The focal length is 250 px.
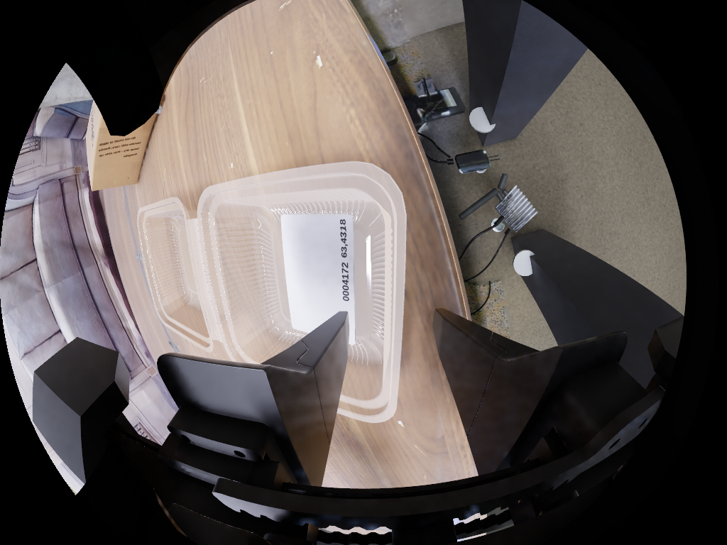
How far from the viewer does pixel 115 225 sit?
14.69 inches

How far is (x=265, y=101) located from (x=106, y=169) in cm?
28.5

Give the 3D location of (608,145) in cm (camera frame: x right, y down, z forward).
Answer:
(96.1, -50.1, 55.4)

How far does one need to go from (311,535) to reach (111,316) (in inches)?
28.39

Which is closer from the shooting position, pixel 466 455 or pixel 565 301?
pixel 466 455

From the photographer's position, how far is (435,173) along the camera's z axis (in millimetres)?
894

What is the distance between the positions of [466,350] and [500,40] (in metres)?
0.37

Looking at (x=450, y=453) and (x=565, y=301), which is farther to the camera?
(x=565, y=301)

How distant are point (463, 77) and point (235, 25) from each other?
0.94 metres

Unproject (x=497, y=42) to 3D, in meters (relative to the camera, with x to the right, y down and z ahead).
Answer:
(0.180, -0.309, 0.201)

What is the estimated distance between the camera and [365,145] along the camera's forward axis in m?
0.13

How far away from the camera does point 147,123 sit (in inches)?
7.81

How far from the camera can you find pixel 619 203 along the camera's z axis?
0.60 metres

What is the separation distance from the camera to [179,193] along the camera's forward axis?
0.21 metres

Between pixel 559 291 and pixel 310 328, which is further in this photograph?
pixel 559 291

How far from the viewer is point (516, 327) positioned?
930 mm

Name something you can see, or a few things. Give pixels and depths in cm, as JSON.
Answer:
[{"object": "clear clamshell container", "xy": [234, 277], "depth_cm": 16.5}, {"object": "white card", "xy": [319, 272], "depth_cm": 16.0}]

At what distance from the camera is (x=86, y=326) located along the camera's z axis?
1.055ft
